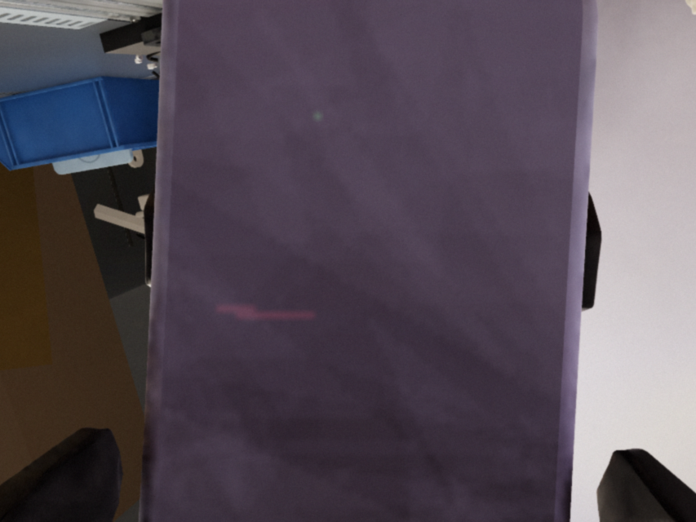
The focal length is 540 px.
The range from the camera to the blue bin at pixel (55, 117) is 85cm.
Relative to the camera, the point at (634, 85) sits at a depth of 63cm.
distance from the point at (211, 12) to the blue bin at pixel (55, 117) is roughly 88cm
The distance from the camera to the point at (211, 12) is 9cm.
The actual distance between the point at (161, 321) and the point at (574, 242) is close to 7cm.
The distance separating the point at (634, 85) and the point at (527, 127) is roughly 65cm.
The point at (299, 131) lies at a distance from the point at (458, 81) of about 3cm.
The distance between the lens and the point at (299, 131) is 9cm.
